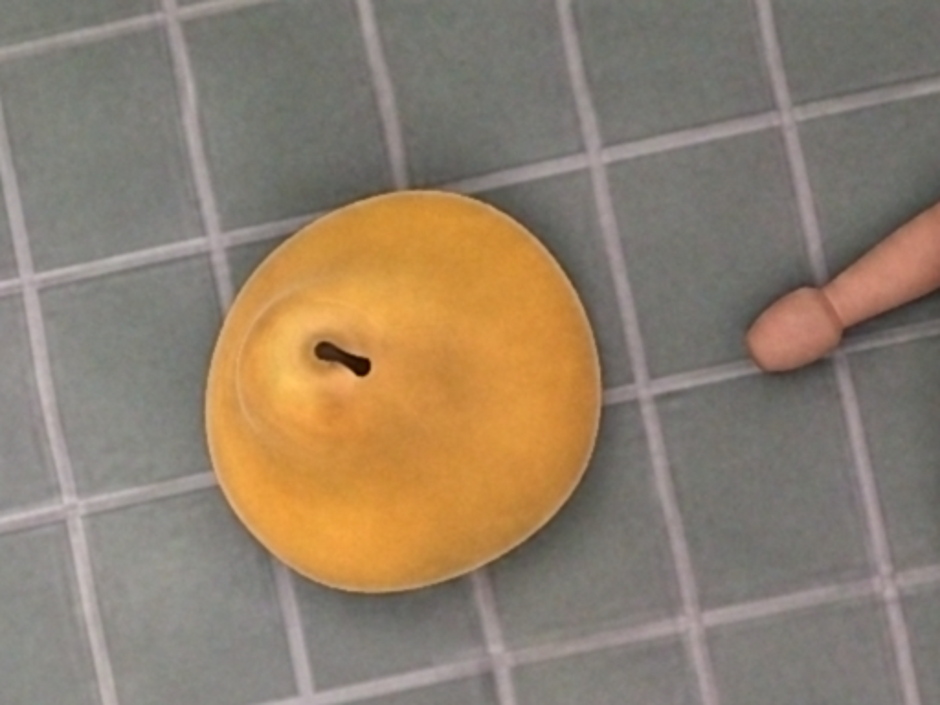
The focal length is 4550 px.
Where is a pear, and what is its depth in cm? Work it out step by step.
Pixel: (357, 452)
Endpoints: (218, 482), (580, 302)
Size in the image = √((580 − 218)² + (482 − 302)²) = 404 px
True size ≈ 7.8 cm
Depth = focal length × true size ÷ size in the image = 4550 × 7.8 ÷ 404 = 87.8 cm
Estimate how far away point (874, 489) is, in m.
0.908
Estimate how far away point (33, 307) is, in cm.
93.3
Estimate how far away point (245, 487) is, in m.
0.875
